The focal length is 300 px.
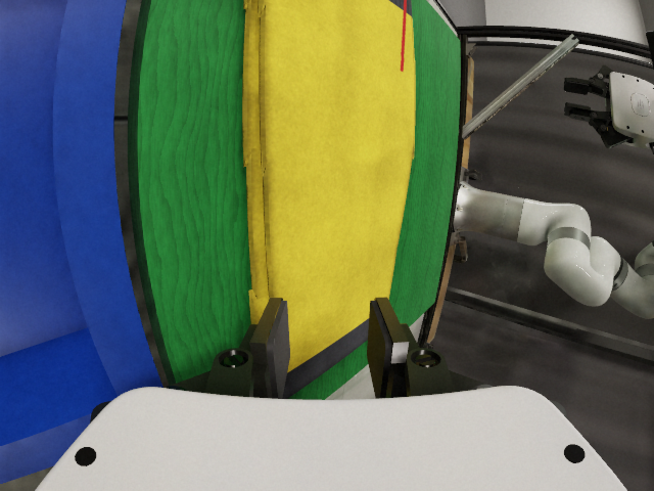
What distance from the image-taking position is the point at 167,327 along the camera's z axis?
112 mm

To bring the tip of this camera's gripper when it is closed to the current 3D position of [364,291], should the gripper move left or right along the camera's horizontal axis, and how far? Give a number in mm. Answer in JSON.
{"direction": "right", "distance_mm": 27}

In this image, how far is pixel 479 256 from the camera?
95.0 cm

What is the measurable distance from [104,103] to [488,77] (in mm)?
1248

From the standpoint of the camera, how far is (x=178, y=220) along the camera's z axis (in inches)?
4.23

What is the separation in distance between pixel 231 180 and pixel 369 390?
1.634 ft

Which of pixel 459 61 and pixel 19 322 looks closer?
pixel 19 322

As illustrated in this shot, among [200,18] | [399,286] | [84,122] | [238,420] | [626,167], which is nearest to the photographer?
[238,420]

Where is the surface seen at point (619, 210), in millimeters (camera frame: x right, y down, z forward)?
(951, -115, 621)

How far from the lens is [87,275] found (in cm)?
7.8

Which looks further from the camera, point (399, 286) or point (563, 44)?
point (563, 44)

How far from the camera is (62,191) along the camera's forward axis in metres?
0.07

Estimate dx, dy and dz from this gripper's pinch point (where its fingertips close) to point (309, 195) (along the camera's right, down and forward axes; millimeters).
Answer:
(-10, -62, 20)

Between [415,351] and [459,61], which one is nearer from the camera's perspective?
[415,351]

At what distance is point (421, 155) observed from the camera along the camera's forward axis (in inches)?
10.30

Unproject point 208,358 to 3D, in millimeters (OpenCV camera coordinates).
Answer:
(-59, 56, 133)

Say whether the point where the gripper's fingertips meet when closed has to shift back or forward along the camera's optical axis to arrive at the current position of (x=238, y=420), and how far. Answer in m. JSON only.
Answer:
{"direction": "back", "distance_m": 0.084}

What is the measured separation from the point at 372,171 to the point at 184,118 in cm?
12.3

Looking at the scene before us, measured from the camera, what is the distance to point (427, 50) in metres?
0.23

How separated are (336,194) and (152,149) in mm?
101

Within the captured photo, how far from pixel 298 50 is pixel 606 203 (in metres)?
1.07

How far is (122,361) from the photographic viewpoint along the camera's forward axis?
0.09 m

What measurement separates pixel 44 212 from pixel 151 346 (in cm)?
11.7

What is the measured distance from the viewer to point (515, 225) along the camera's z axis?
51.6cm

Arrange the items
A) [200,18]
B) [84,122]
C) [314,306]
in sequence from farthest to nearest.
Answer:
[314,306]
[200,18]
[84,122]

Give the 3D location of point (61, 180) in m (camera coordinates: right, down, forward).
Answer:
(-0.084, -0.020, 0.065)

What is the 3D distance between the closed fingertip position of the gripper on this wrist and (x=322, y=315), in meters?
0.05
